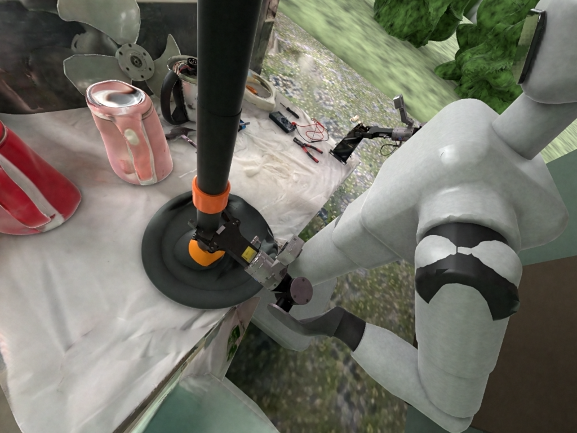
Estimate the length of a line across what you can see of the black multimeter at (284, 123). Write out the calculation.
Real size ≈ 14.0 cm
Edge pixels: (272, 112), (292, 131)
Apparent size = √((292 - 272)² + (131 - 112)²) = 28 px
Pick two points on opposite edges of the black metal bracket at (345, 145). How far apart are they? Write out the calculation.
Real size ≈ 19.8 cm
Edge pixels: (337, 159), (361, 122)
Apparent size = √((361 - 337)² + (159 - 122)²) = 44 px
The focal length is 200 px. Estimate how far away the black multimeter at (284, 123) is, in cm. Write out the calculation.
Distance from the camera = focal length × real size / apparent size = 200 × 14.0 / 28 = 100.0 cm
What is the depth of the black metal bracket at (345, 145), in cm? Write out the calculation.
Distance from the camera = focal length × real size / apparent size = 200 × 19.8 / 44 = 90.0 cm
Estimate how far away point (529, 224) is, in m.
0.256
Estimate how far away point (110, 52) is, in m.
0.815
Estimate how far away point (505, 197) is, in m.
0.246
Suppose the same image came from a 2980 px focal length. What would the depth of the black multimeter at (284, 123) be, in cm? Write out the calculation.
Distance from the camera = focal length × real size / apparent size = 2980 × 14.0 / 28 = 1490.0 cm
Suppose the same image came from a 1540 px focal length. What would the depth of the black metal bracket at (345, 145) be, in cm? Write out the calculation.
Distance from the camera = focal length × real size / apparent size = 1540 × 19.8 / 44 = 693.0 cm
